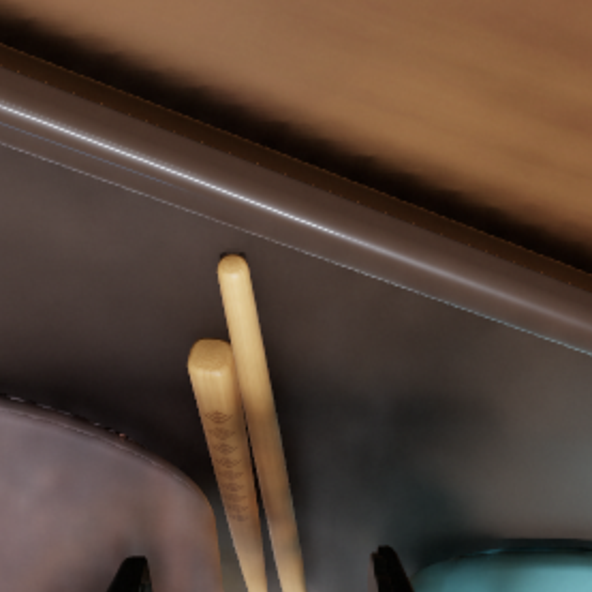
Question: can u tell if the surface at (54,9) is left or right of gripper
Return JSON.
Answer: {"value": "left"}

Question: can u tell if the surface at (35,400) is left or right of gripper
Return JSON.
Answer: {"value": "left"}

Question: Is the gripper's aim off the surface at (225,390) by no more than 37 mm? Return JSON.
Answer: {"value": true}

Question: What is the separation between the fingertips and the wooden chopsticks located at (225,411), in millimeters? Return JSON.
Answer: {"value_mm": 27}

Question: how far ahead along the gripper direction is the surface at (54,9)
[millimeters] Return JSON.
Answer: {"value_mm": 10}

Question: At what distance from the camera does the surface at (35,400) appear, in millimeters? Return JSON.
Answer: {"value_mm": 156}

